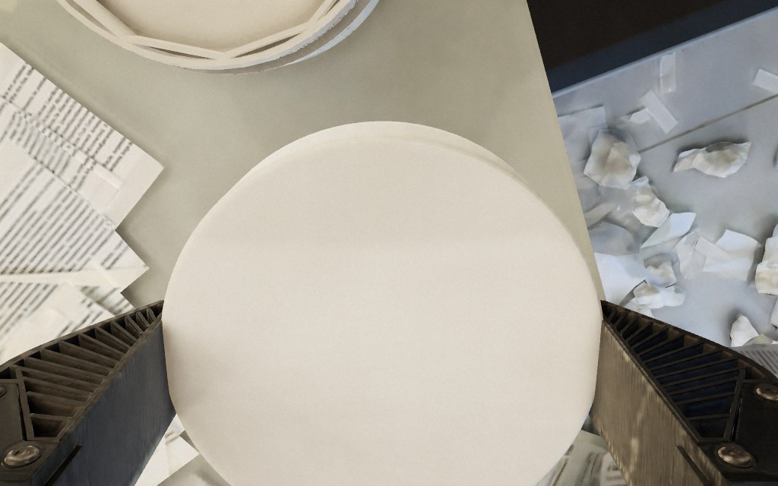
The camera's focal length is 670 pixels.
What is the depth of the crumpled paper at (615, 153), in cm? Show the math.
Actual size ≈ 8.2 cm
Edges: (605, 185), (623, 131)
Size in pixels = √((623 - 605)² + (185 - 131)²) = 57 px
Distance from the camera = focal length × actual size / size in pixels = 670 × 8.2 / 57 = 96.4 cm
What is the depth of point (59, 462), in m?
0.104
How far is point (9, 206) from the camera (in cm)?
26.1
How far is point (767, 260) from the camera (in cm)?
103.5
